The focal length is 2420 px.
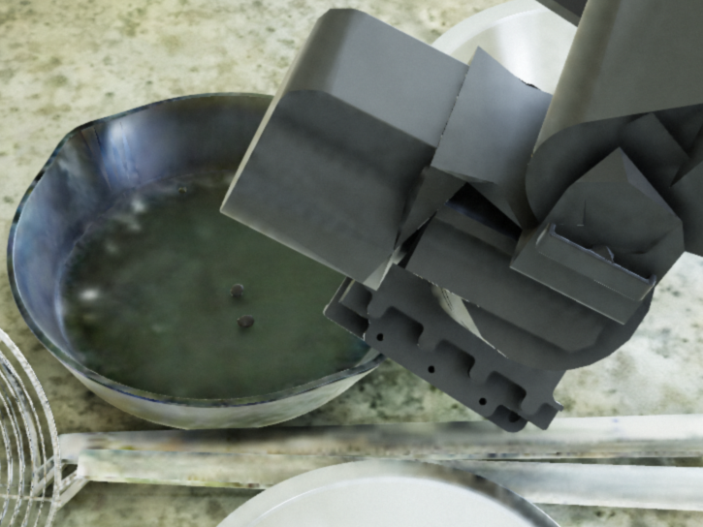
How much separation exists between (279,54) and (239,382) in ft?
0.597

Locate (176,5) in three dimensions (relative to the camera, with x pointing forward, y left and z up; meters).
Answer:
(1.033, 0.074, 0.110)

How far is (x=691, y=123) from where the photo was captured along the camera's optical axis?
2.021 feet

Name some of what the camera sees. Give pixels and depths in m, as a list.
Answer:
- silver utensil (531,482): 0.841 m

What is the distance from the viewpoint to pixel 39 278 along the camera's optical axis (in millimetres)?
904

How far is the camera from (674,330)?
906 millimetres

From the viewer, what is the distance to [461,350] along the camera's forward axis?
79.5cm

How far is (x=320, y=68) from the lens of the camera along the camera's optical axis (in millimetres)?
665

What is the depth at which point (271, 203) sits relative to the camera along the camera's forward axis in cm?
68.1

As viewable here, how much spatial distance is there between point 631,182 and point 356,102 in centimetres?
8.6

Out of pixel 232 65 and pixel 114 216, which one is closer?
pixel 114 216

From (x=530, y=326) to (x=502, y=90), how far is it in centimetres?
6.7

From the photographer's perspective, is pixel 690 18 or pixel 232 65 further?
pixel 232 65

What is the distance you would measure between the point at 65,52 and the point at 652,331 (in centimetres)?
28.0

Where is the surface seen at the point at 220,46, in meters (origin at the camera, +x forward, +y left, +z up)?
(1.015, 0.055, 0.091)

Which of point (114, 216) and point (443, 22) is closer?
point (114, 216)

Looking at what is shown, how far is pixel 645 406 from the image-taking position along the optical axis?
881 mm

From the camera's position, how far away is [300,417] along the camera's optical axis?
0.880m
